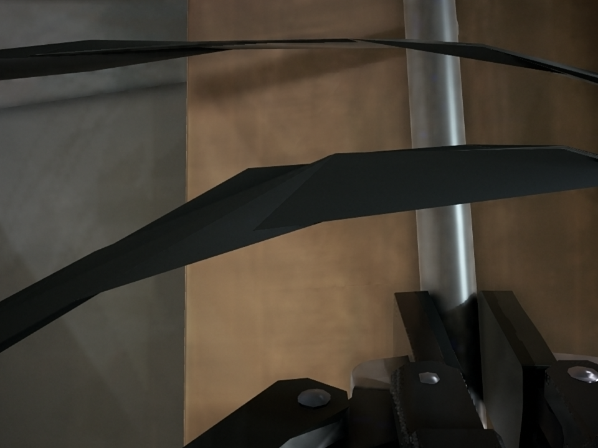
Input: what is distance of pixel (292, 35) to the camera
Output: Around 22.5 centimeters
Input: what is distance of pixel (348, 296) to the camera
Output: Around 20.5 centimeters
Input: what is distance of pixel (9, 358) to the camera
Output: Around 37.2 centimeters
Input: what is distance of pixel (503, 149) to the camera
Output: Around 7.3 centimeters
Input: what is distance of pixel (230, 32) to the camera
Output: Around 23.1 centimeters
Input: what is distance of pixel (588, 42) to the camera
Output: Around 19.8 centimeters
